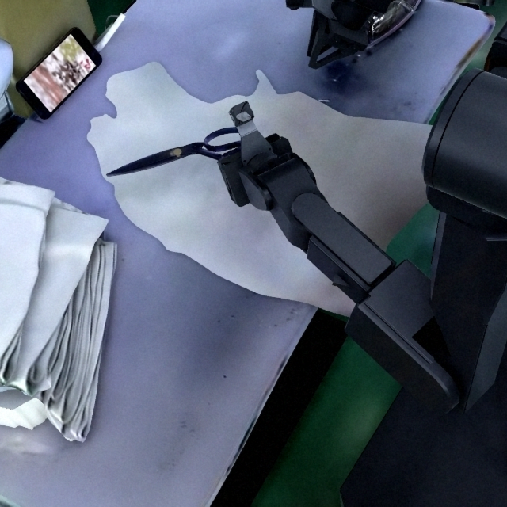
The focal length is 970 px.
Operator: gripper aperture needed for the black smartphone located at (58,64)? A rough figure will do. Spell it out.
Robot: eight centimetres
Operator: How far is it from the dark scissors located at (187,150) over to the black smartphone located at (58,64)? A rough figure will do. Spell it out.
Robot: thirty-five centimetres
